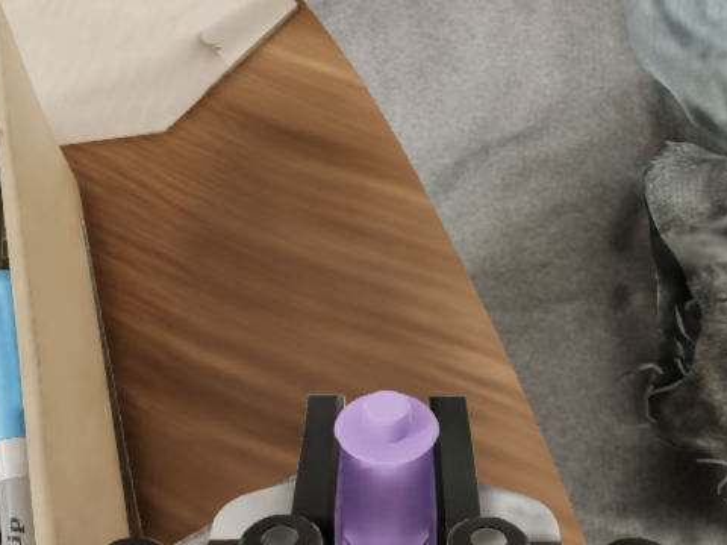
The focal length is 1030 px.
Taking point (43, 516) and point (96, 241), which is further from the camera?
point (96, 241)

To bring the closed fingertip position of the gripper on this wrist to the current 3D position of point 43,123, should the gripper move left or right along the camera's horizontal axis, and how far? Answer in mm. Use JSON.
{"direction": "left", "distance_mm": 124}

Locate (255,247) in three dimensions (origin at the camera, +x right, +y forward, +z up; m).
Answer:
(-0.044, 0.417, 0.010)

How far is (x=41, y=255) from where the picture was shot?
31.3 centimetres

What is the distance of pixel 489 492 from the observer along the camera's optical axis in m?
0.17

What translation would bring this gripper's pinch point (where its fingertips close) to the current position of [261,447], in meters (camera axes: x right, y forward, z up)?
(-0.041, 0.176, -0.031)

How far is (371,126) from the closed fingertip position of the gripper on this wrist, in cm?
27.5

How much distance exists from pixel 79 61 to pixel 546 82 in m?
0.65

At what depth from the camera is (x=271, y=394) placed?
38.0cm

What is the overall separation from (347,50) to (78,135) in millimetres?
666

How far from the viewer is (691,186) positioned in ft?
2.98

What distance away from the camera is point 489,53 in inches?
41.86

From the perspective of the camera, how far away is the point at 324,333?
1.289ft

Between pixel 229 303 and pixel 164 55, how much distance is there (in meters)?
0.14

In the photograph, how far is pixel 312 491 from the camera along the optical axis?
161 mm

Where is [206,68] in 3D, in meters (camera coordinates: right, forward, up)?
(-0.071, 0.470, 0.092)

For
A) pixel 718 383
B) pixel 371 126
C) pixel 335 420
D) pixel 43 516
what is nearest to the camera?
pixel 335 420

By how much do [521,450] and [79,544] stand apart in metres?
0.16

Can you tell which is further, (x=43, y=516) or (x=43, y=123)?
(x=43, y=123)

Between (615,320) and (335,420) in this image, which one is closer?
(335,420)

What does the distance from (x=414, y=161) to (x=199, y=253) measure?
609 millimetres

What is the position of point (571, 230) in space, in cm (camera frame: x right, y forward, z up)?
(19.1, 93.8, 3.8)

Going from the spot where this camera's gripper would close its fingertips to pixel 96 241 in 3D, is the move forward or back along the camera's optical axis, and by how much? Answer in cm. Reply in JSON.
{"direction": "forward", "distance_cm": 23.0}

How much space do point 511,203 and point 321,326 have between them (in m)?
0.59

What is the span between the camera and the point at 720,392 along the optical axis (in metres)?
0.80

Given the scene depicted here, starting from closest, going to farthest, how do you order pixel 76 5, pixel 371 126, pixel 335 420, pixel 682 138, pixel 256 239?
pixel 335 420 → pixel 256 239 → pixel 371 126 → pixel 76 5 → pixel 682 138

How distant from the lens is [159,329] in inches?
15.65
